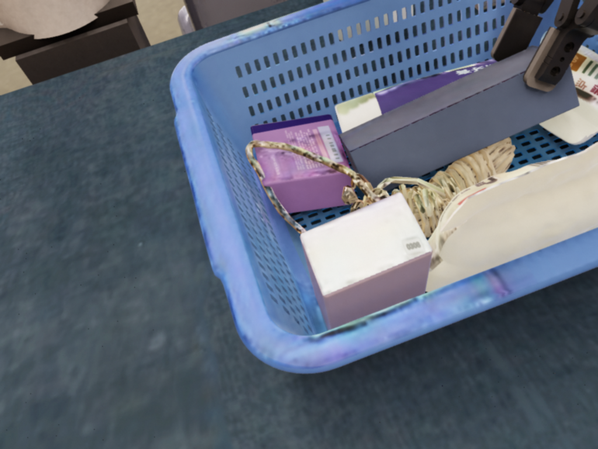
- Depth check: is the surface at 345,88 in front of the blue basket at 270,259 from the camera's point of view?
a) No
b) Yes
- a
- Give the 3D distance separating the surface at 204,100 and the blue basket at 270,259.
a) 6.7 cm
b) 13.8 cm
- b
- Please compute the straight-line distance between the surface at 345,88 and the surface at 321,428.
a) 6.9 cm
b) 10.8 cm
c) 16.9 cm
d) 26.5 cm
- d
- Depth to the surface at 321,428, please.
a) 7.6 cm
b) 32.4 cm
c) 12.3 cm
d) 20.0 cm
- b
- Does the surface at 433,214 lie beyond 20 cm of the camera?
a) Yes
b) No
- a
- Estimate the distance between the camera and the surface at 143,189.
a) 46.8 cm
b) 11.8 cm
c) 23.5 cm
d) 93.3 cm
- a
